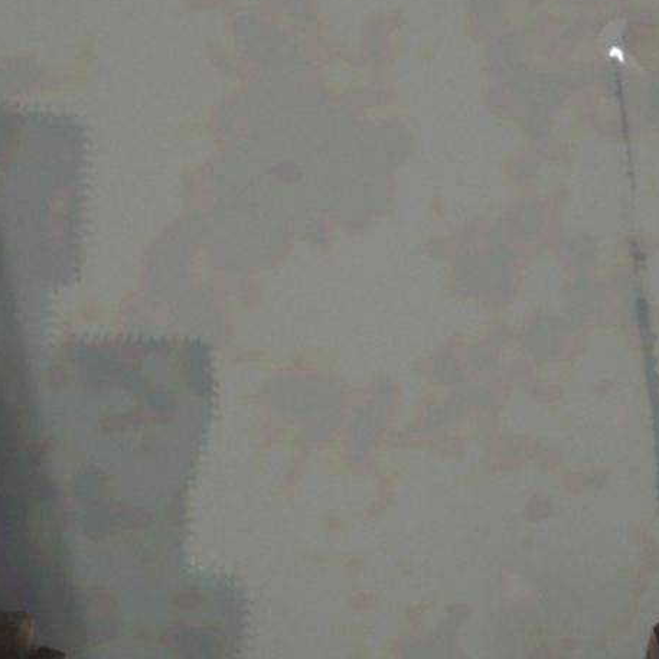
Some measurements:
<question>What distance separates the spot at <354, 478> from the camera? Say it as you would aloud.</question>
<answer>one hundred ninety-nine millimetres</answer>
<question>Estimate how far from the lens the spot at <140, 599> is. Say it as you would aloud.</question>
<answer>one hundred ninety-four millimetres</answer>
<question>How far away from the viewer does the spot at <157, 437> sit? Say it as you would aloud.</question>
<answer>one hundred ninety-three millimetres</answer>
